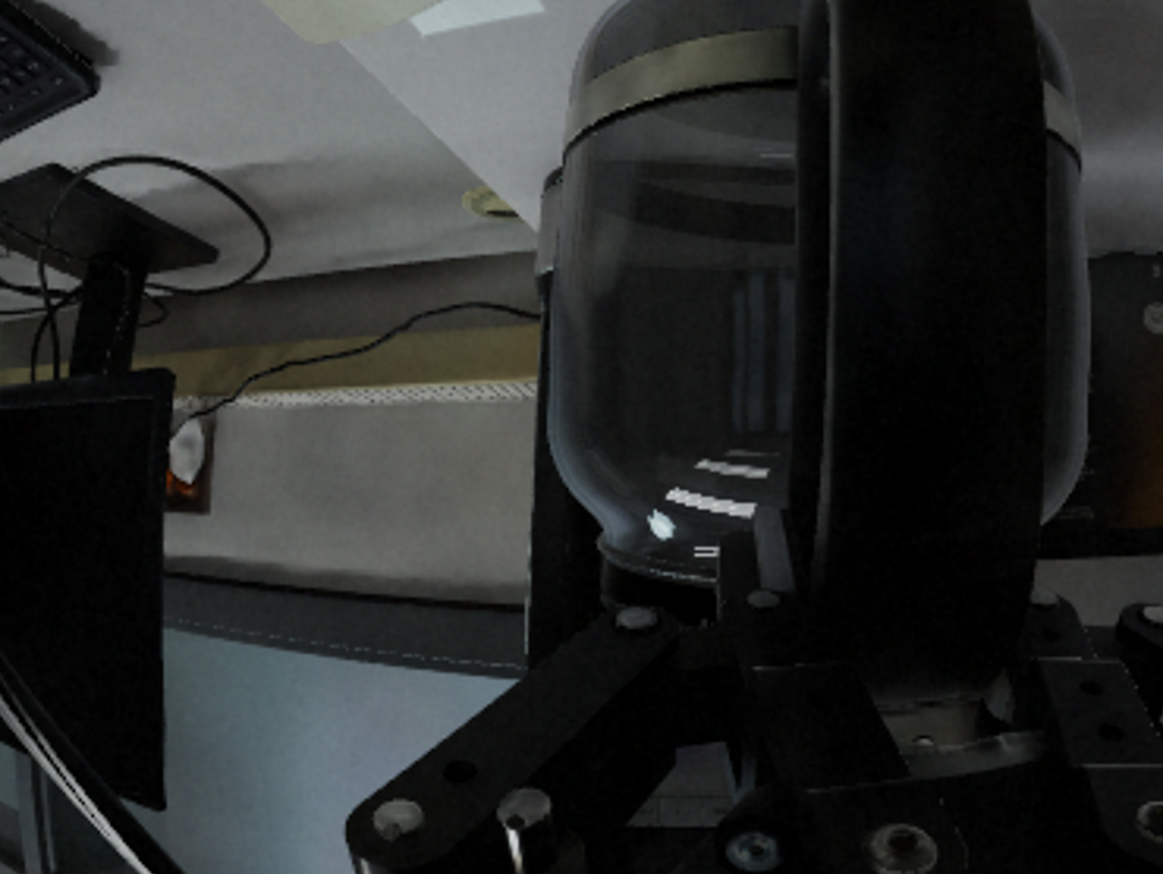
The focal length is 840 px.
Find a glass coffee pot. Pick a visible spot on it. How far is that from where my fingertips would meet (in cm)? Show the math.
Where the fingertips would meet: pixel (855, 551), depth: about 16.5 cm
Glass coffee pot: pixel (759, 243), depth: about 16.3 cm
Ahead = object depth - fingertip depth = 16.3 - 16.5 = -0.2 cm
Right of the fingertips: about -2.0 cm
Down from the fingertips: about -6.1 cm
Straight-line distance = sqrt(ahead^2 + right^2 + down^2) = sqrt((-0.2)^2 + (-2.0)^2 + (-6.1)^2) = 6.4 cm
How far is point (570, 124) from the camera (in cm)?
20.8
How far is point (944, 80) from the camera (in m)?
0.102
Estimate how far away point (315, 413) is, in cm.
86.3
